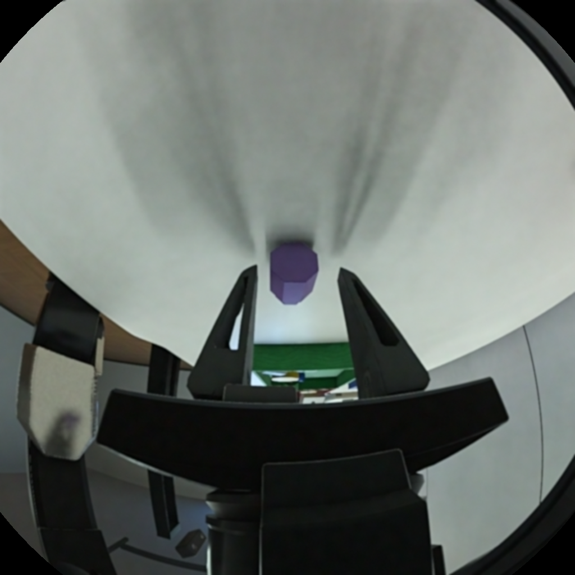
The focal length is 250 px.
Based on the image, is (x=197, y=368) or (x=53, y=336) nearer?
(x=197, y=368)

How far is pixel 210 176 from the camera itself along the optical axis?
0.285 feet

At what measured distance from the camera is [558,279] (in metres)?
0.156

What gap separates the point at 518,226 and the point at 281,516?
6.79 inches

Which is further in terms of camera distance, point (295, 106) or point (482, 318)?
point (482, 318)

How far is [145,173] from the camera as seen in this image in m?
0.082

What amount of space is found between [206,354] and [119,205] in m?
0.081

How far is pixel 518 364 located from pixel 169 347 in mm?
573

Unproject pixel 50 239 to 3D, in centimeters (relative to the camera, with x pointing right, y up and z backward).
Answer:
(-15.0, 3.0, -10.7)

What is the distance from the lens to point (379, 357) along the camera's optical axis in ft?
0.245

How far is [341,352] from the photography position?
276 mm

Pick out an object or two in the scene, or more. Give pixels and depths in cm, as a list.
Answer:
- plug (300,269): 11.6 cm

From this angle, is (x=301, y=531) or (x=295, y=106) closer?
(x=301, y=531)

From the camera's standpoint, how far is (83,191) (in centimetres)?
8.3

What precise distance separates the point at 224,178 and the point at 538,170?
0.478 feet

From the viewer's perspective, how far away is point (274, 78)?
0.180 feet

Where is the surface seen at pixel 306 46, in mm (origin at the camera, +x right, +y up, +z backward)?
(5, 65, -46)

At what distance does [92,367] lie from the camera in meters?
0.171
